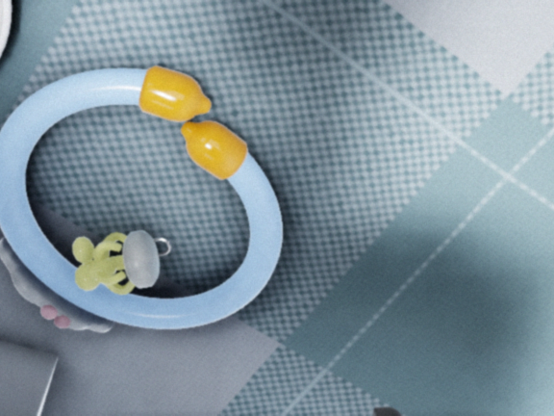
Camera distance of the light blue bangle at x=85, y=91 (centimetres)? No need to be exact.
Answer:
~14 cm
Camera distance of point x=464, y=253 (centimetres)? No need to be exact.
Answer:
~17 cm
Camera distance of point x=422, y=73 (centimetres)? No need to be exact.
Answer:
~15 cm
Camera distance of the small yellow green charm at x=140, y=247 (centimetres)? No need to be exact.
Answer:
~16 cm
